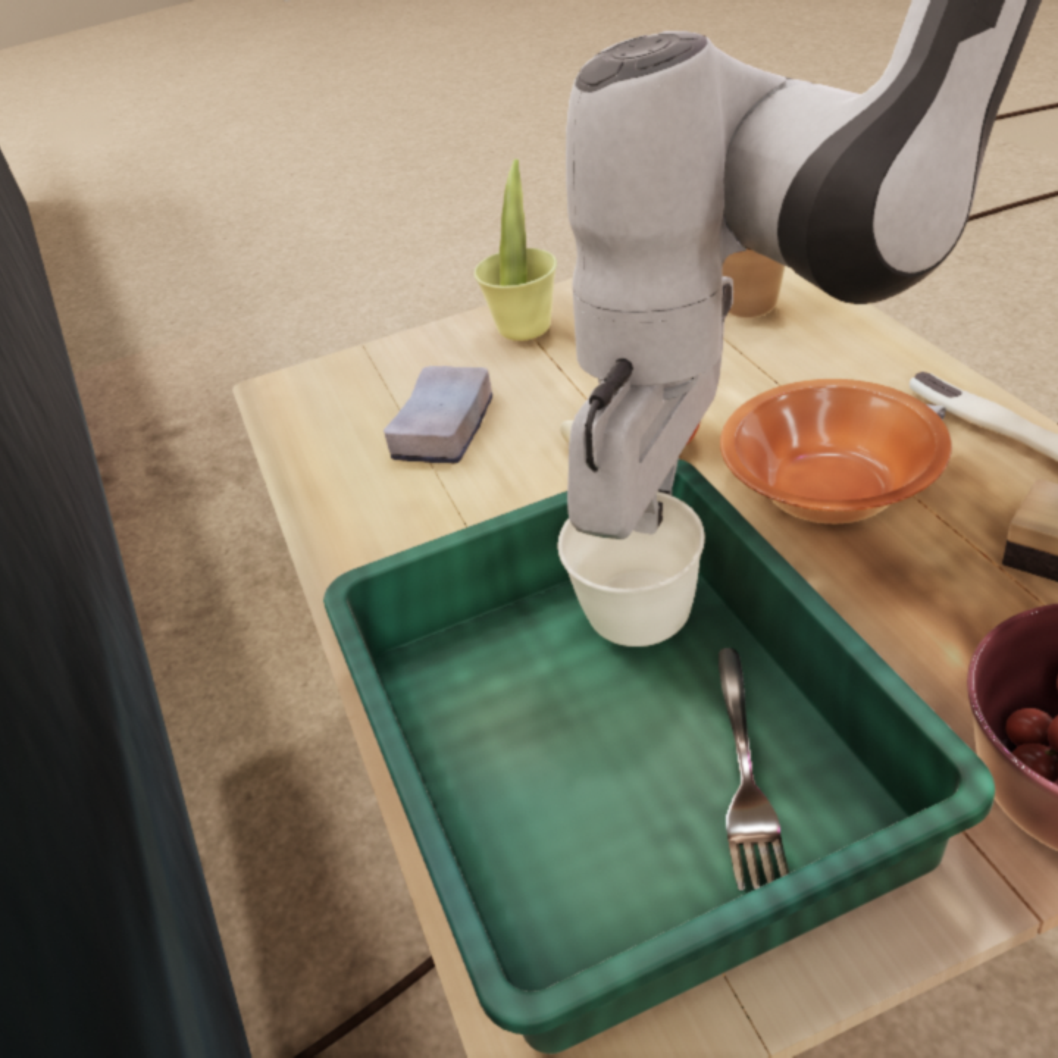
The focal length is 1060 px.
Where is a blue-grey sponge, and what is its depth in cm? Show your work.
Location: (460, 407)
Edges: (411, 396), (474, 434)
Apparent size = sqrt((474 - 411)^2 + (434 - 396)^2) = 74 px
Real size: about 6.7 cm
Depth = focal length * real size / apparent size = 1060 * 6.7 / 74 = 96.0 cm
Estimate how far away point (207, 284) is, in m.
2.34
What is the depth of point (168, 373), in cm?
204.9
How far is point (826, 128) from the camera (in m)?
0.53
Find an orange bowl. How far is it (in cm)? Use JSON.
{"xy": [830, 468], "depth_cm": 82.8}
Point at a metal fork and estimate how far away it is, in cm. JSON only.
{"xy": [757, 823], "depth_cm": 59.2}
